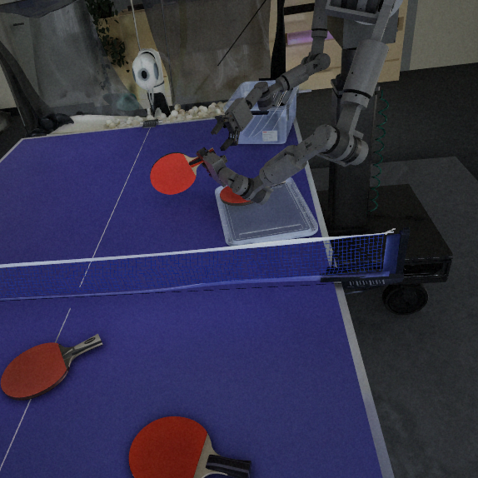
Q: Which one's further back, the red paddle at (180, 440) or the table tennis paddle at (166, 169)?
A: The table tennis paddle
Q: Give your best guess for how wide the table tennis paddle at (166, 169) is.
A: 0.5 feet
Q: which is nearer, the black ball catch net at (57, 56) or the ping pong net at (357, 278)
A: The ping pong net
